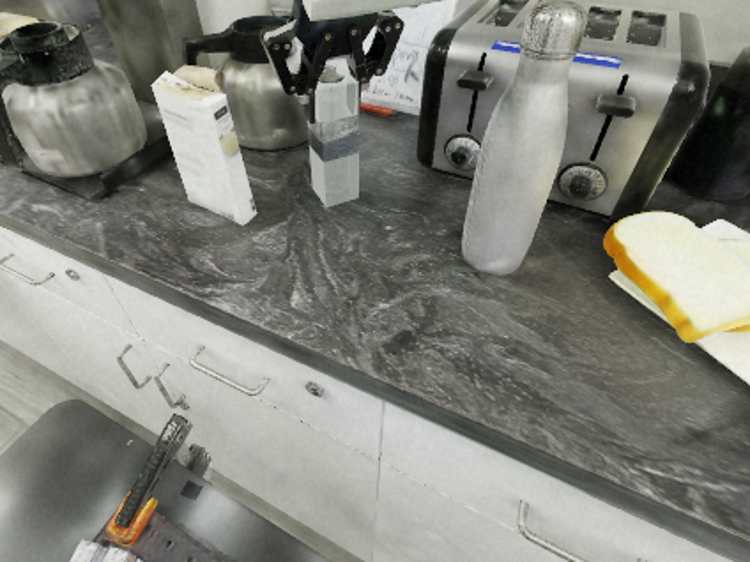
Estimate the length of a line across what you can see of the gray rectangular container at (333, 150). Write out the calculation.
Real size ≈ 16.3 cm
Edge pixels: (333, 65), (333, 205)
Size in pixels = 205 - 65 = 140 px
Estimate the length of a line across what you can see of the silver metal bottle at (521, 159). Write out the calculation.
Real size ≈ 6.8 cm
Edge pixels: (479, 149), (557, 168)
Size in pixels = √((557 - 479)² + (168 - 149)²) = 80 px
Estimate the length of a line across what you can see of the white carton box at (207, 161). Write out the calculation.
Real size ≈ 17.9 cm
Edge pixels: (183, 65), (220, 213)
Size in pixels = √((220 - 183)² + (213 - 65)²) = 153 px
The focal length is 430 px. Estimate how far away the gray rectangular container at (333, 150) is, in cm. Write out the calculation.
Distance from the camera = focal length × real size / size in pixels = 430 × 16.3 / 140 = 50.1 cm
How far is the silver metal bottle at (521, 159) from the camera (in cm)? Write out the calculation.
Distance from the camera = focal length × real size / size in pixels = 430 × 6.8 / 80 = 36.5 cm
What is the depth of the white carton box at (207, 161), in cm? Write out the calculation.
Distance from the camera = focal length × real size / size in pixels = 430 × 17.9 / 153 = 50.3 cm
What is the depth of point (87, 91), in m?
0.567
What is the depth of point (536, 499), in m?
0.405
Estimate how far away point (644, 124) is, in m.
0.440
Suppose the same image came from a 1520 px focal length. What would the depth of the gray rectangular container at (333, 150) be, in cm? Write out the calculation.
Distance from the camera = focal length × real size / size in pixels = 1520 × 16.3 / 140 = 177.0 cm
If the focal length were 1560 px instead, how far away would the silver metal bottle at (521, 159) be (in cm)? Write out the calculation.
Distance from the camera = focal length × real size / size in pixels = 1560 × 6.8 / 80 = 132.6 cm
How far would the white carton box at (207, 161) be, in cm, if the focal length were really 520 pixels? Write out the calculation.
Distance from the camera = focal length × real size / size in pixels = 520 × 17.9 / 153 = 60.8 cm
